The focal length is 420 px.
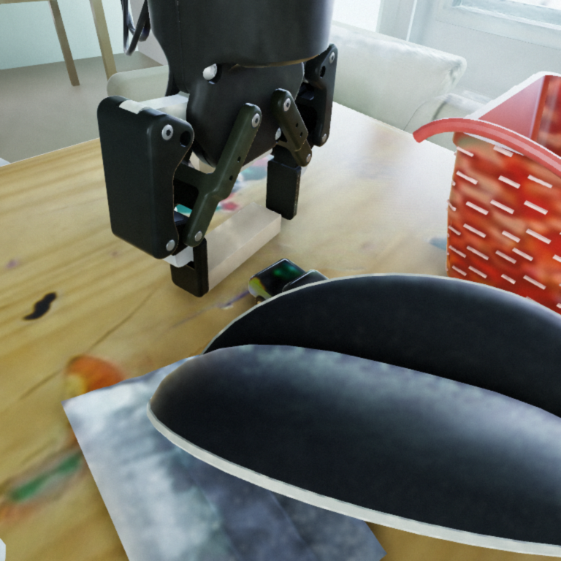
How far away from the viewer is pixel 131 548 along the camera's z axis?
0.13 meters

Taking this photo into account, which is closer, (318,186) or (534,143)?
(534,143)

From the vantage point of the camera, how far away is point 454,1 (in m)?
1.55

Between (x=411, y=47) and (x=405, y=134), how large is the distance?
1.26m

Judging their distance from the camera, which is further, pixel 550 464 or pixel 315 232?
pixel 315 232

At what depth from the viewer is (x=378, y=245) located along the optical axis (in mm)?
282

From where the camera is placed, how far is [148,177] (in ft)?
0.49

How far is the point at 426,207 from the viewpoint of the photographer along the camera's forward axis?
0.32 meters

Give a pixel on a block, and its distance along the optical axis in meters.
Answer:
(223, 242), 0.250 meters

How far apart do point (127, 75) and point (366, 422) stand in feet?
6.47

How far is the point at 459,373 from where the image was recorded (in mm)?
129

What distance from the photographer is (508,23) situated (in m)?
1.42

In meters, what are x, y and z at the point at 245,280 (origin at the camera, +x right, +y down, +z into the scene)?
(-0.020, 0.000, 0.248)

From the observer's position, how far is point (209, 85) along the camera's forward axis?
16.1cm

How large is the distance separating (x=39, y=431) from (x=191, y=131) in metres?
0.14

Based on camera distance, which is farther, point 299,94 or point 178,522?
point 299,94

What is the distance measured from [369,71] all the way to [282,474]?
162.6 cm

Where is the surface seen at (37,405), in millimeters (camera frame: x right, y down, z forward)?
(-105, 54, 182)
